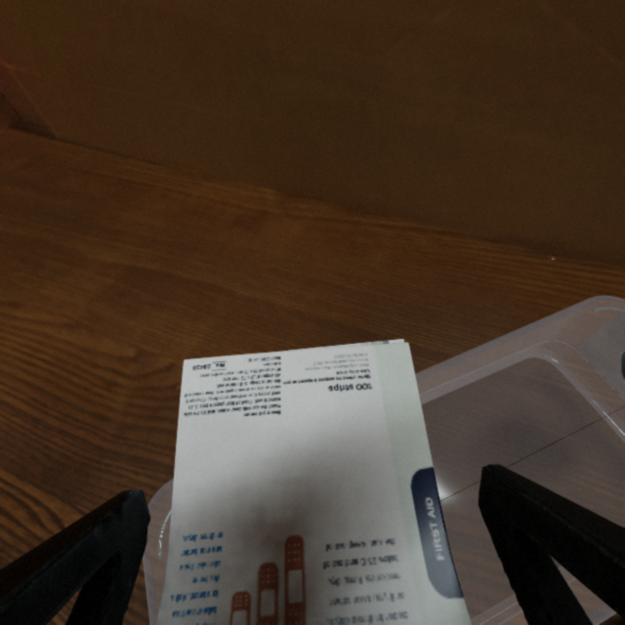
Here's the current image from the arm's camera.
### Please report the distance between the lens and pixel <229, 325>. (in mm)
328 millimetres

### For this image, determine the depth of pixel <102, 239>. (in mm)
400 millimetres

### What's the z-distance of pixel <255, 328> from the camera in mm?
325 millimetres

